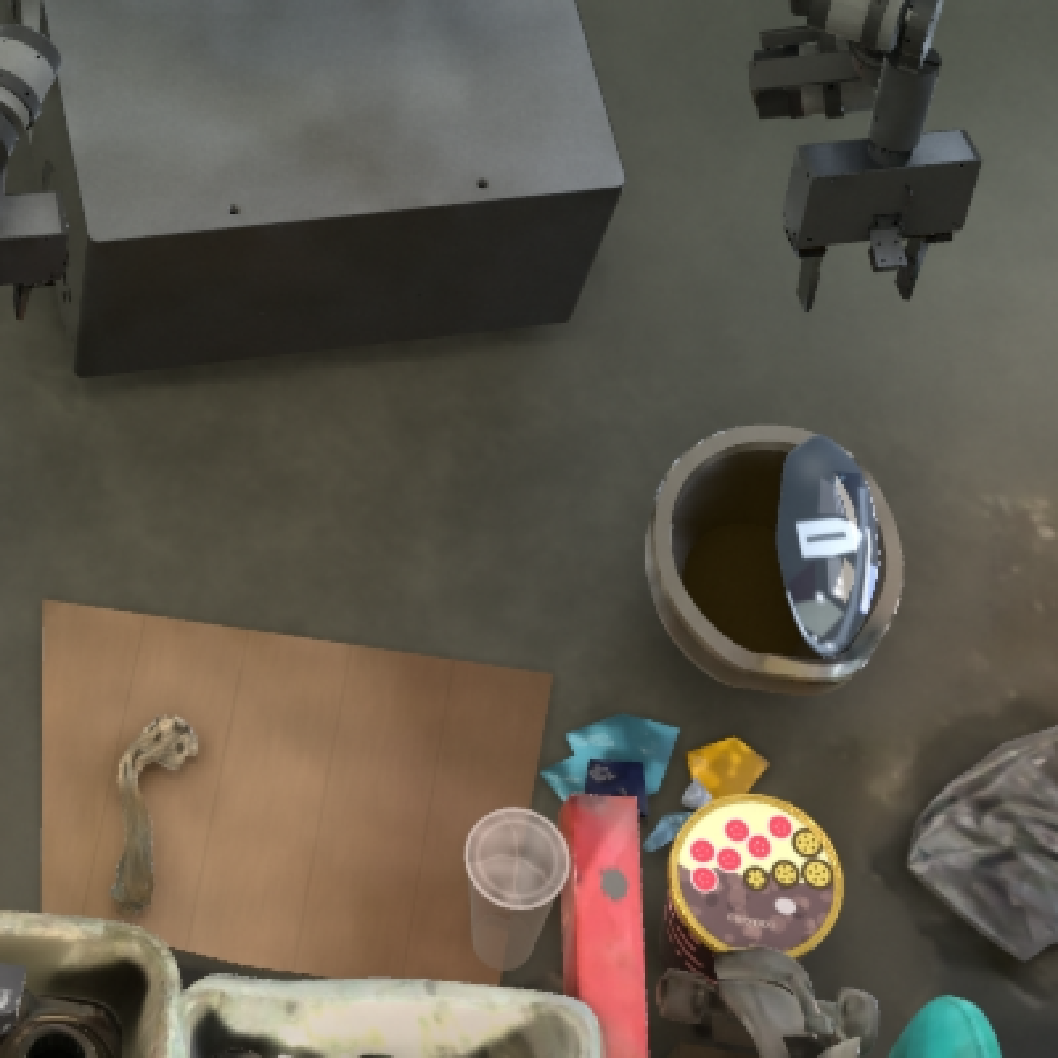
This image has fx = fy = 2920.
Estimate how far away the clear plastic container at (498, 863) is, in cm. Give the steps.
Actual size ≈ 8.3 cm
Opposite edges: (470, 888), (560, 888)
Size in the image = 560 − 470 = 90 px
Depth = focal length × actual size / size in the image = 2920 × 8.3 / 90 = 269.3 cm
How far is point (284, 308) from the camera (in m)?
2.971
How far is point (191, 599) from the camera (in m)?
2.983
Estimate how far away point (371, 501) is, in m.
3.058
